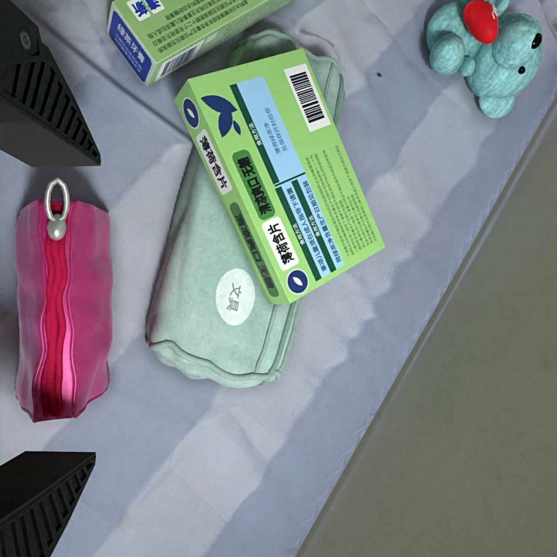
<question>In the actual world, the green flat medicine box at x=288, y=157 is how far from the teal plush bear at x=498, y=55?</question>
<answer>0.211 m.</answer>
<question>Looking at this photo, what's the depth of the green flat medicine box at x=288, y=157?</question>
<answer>0.247 m.</answer>
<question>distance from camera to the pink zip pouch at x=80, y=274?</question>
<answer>0.202 m.</answer>
